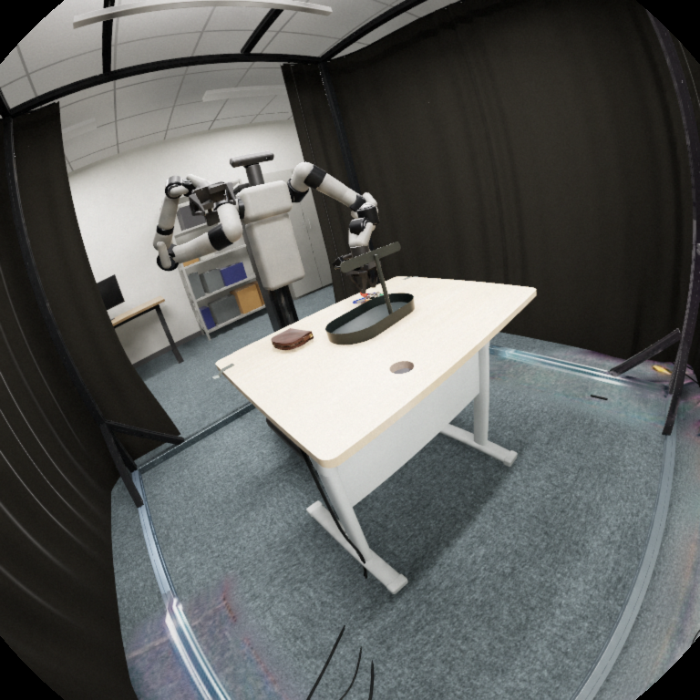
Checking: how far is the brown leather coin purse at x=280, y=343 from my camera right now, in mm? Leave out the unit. 796
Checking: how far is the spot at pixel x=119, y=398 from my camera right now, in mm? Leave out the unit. 1551
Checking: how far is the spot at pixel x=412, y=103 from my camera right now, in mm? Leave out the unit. 1679
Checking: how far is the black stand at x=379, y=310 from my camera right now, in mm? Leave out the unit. 917
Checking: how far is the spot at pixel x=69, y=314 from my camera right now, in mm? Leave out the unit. 1260
